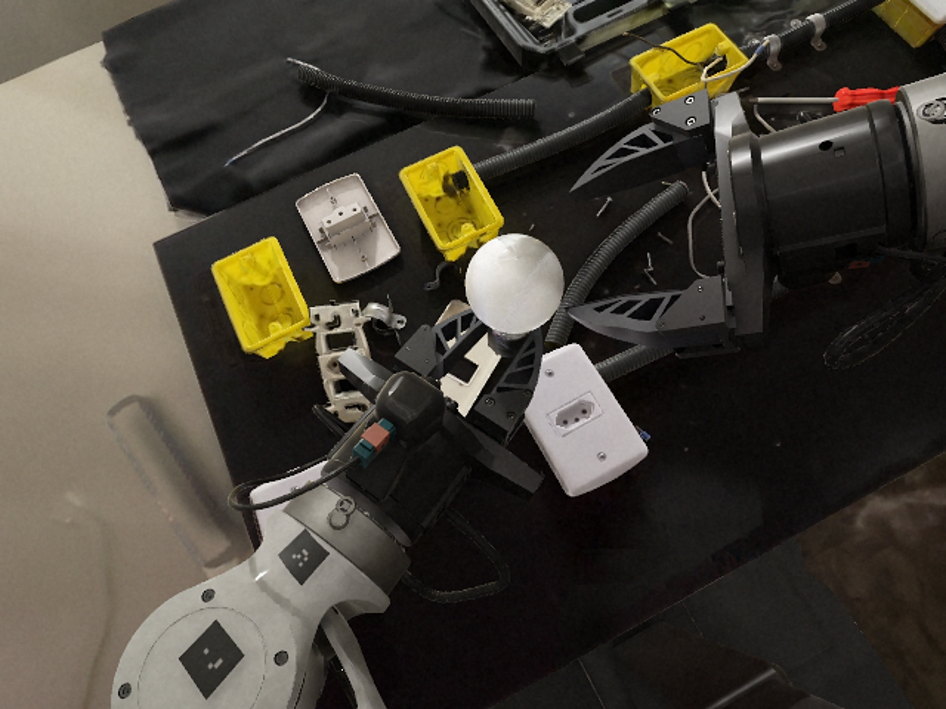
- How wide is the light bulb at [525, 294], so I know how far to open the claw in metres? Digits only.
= 0.056
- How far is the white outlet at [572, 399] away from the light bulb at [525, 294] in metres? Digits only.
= 0.189
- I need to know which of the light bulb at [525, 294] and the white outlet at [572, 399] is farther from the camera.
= white outlet
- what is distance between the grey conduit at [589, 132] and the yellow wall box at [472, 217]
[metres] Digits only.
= 0.159
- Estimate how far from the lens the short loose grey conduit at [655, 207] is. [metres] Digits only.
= 0.578
